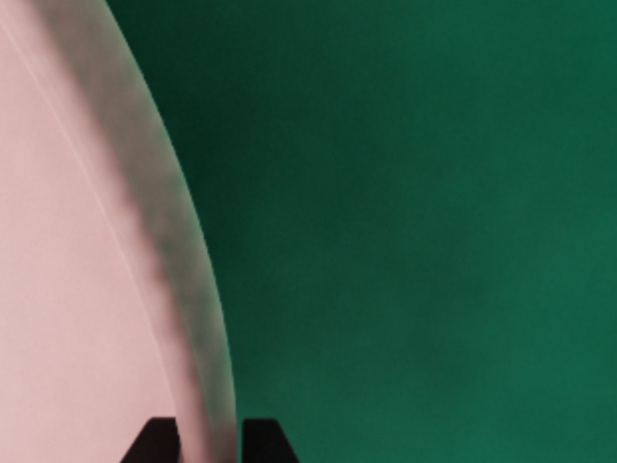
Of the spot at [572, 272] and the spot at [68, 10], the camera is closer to the spot at [68, 10].
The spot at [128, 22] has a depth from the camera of 0.140 m.
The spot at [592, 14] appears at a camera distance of 0.114 m.
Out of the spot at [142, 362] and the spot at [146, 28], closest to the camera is the spot at [142, 362].
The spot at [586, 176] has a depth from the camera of 0.126 m.
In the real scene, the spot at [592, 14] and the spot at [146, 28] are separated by 0.061 m, point to point.
